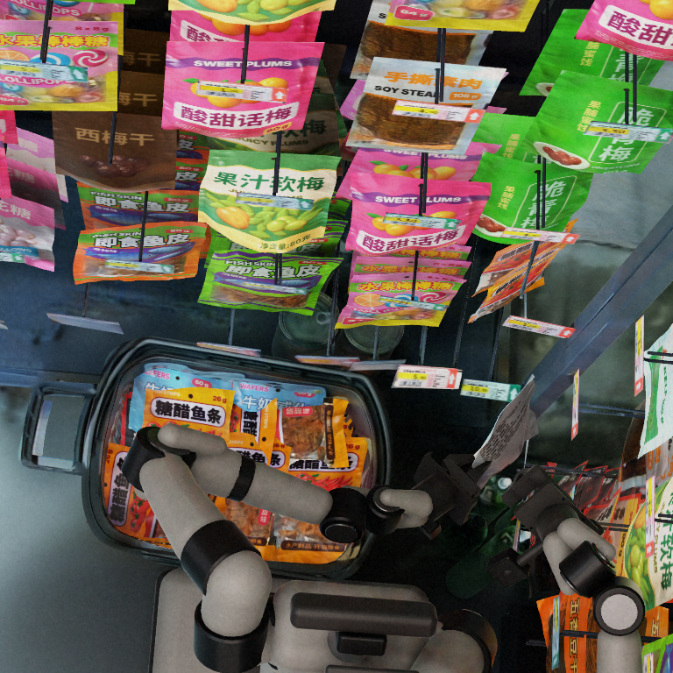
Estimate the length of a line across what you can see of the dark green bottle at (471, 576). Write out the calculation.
Real size ≈ 6.3 cm
Edge pixels: (459, 561), (481, 587)
Size in pixels = √((481 − 459)² + (587 − 561)²) = 34 px
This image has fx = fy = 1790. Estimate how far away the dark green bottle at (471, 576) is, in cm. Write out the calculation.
Distance from the camera = focal length × real size ÷ size in pixels = 1790 × 6.3 ÷ 34 = 331.7 cm
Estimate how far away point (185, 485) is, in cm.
233.5
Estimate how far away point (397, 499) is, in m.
2.53
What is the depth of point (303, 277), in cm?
267.3
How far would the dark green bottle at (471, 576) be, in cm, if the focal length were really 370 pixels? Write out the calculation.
Distance from the camera = focal length × real size ÷ size in pixels = 370 × 6.3 ÷ 34 = 68.6 cm
